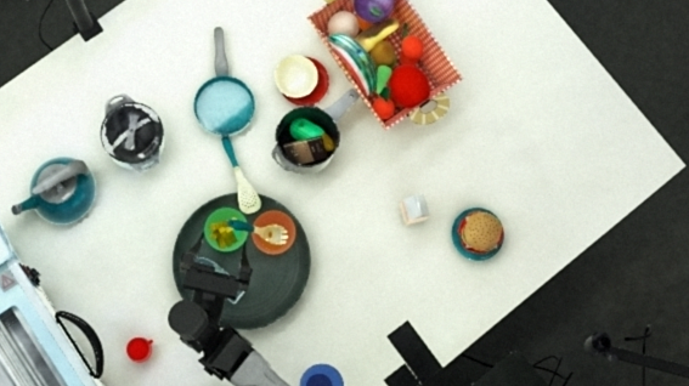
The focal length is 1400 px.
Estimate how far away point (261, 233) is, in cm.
252.9
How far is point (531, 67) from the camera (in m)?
2.719
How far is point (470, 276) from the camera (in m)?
2.600
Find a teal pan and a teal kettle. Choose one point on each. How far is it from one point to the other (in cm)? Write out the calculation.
Teal pan: at (213, 111), depth ≈ 264.0 cm
Teal kettle: at (82, 202), depth ≈ 252.4 cm
Gap in the image plane ≈ 27.4 cm
Depth gap = 264.0 - 252.4 = 11.6 cm
Straight-line distance = √(gap in the image plane² + depth gap²) = √(27.4² + 11.6²) = 29.8 cm
